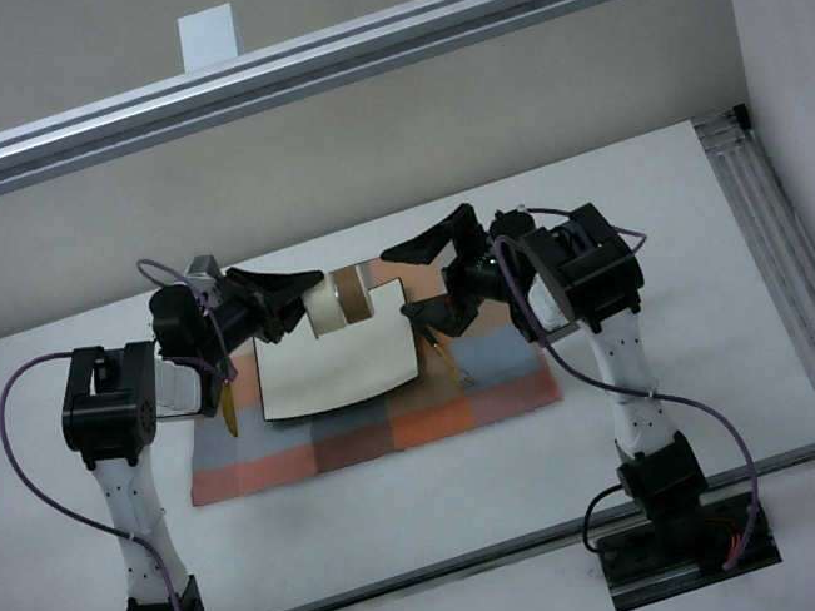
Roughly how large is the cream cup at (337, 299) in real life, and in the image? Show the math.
True size ≈ 8.2 cm
Opposite edges: (305, 311), (367, 290)
Size in pixels = √((367 − 305)² + (311 − 290)²) = 65 px
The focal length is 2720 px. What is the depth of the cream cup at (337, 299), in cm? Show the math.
Distance = focal length × true size / size in pixels = 2720 × 8.2 / 65 = 343.1 cm
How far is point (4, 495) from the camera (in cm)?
362.3
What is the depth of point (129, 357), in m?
3.09
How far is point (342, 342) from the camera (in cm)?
366.4
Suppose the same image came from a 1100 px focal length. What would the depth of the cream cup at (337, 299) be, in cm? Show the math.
Distance = focal length × true size / size in pixels = 1100 × 8.2 / 65 = 138.8 cm
